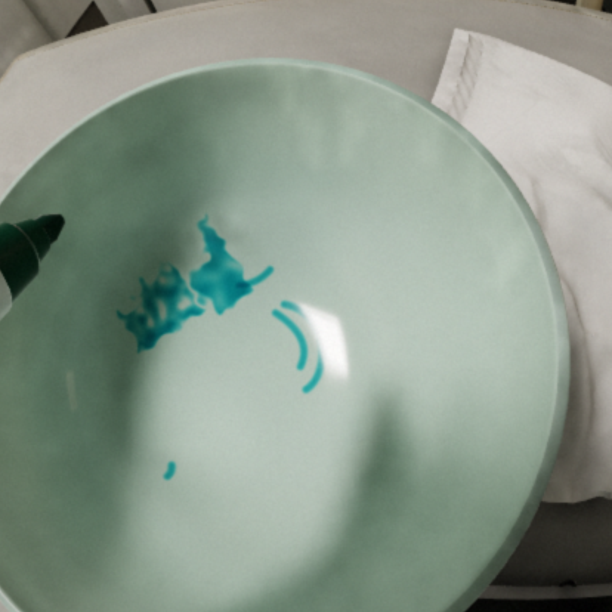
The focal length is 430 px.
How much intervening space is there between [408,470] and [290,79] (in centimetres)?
10.8

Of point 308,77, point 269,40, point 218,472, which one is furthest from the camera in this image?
point 269,40

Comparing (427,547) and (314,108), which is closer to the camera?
(427,547)

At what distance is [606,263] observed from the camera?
136mm

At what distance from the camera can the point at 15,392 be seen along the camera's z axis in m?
0.11

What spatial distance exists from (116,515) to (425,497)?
0.289 ft

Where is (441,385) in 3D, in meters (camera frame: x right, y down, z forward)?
(0.037, 0.021, 0.112)

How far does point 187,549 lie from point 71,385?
0.217 feet

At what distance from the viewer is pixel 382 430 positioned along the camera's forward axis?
0.12 metres

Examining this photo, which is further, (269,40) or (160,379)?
(269,40)

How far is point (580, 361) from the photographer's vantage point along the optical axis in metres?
0.12

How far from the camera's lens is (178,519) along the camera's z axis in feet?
0.38

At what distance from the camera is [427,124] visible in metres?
0.09

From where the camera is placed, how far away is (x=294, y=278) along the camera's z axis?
148 mm

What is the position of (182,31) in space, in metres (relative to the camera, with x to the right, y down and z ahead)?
(-0.076, -0.183, 0.238)

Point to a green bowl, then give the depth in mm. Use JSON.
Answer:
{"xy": [269, 376], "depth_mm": 142}

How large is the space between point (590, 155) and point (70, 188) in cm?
19.8

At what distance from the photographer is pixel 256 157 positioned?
13.1cm
